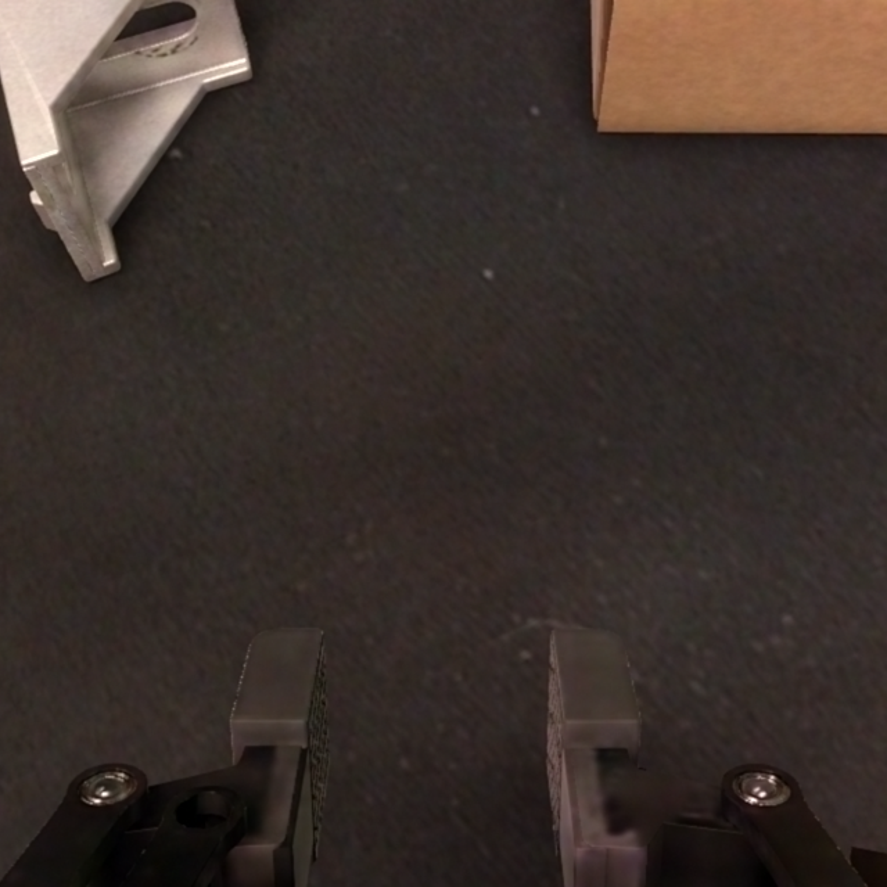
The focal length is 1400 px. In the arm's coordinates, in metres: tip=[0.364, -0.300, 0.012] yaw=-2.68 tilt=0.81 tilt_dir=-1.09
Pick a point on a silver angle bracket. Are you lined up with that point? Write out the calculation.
Silver angle bracket: pixel (92, 147)
Going straight down, the gripper lands at: (448, 792)
Gap right in the picture: about -0.064 m
Gap up in the picture: about 0.113 m
Picture right, in the arm's axes = (cos(yaw), sin(yaw)) = (cos(-2.68), sin(-2.68)) = (-0.895, -0.445)
Picture up, in the arm's axes = (-sin(yaw), cos(yaw)) = (0.445, -0.895)
Move = gap right * picture right + gap up * picture up = -0.064 * (-0.895, -0.445) + 0.113 * (0.445, -0.895) = (0.108, -0.073) m
New position = tip + move = (0.364, -0.300) + (0.108, -0.073) = (0.472, -0.373) m
Distance to move = sqrt(0.108^2 + (-0.073)^2) = 0.130 m
Lined up (within 0.02 m)? 0.130 >= 0.02, so no
